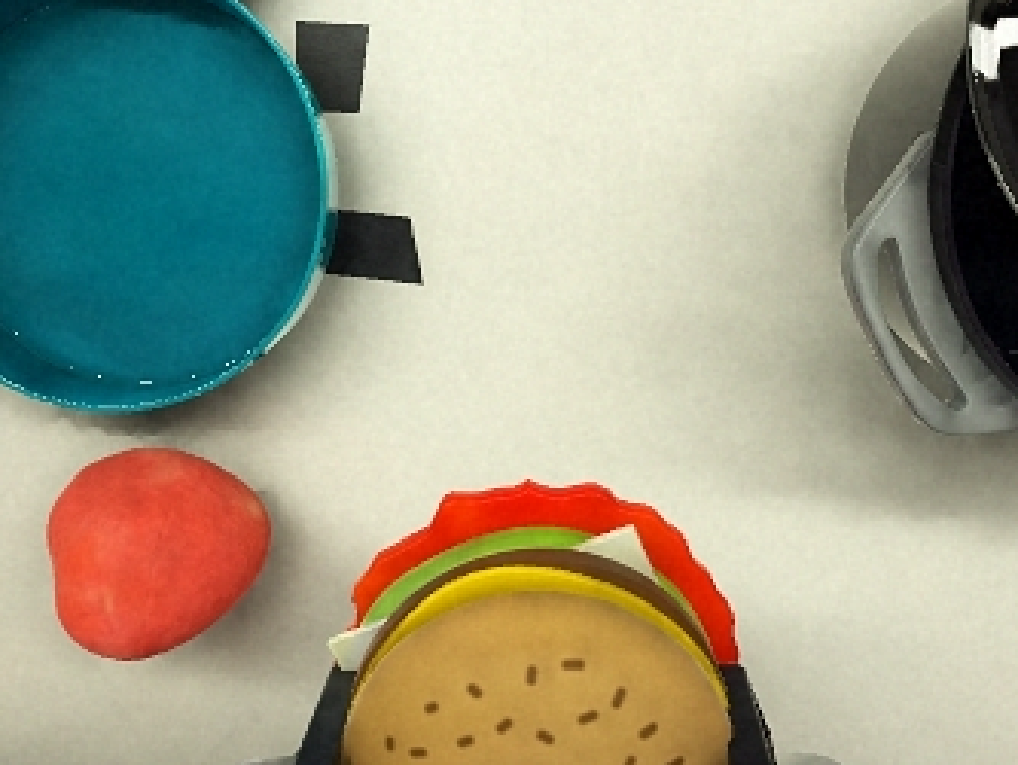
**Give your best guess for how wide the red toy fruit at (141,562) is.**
52 millimeters

